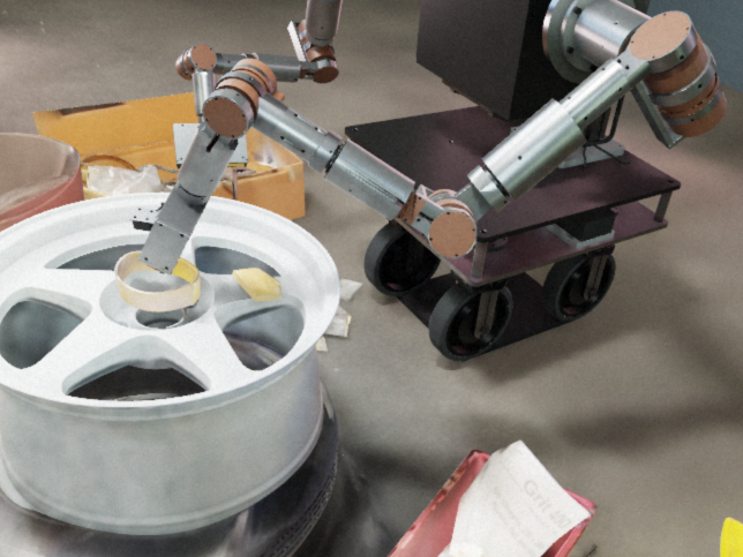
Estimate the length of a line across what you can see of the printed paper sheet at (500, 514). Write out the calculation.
True span ≈ 14.9 cm
Edge pixels: (472, 483), (539, 556)
Apparent span = √((539 - 472)² + (556 - 483)²) = 99 px
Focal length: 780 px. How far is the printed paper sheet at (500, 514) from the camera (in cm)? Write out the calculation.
Depth = focal length × true span / apparent span = 780 × 14.9 / 99 = 117.4 cm
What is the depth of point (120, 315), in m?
1.10
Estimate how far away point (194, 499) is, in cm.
102.6
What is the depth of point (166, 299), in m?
1.03
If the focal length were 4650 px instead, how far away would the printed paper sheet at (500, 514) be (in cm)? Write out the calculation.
Depth = focal length × true span / apparent span = 4650 × 14.9 / 99 = 699.8 cm
